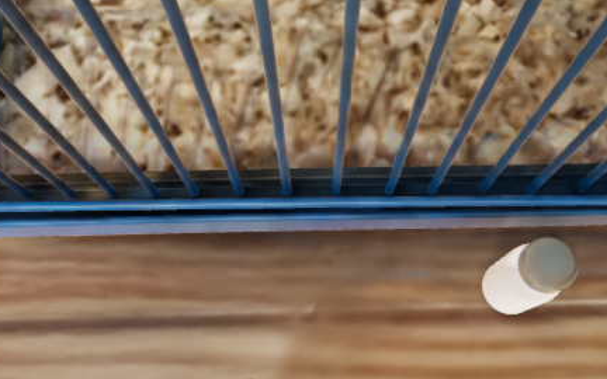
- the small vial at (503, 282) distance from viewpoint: 9.1 inches
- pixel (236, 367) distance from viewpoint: 10.1 inches
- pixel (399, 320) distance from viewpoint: 10.2 inches
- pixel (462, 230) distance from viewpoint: 10.7 inches
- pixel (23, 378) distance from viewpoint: 10.1 inches
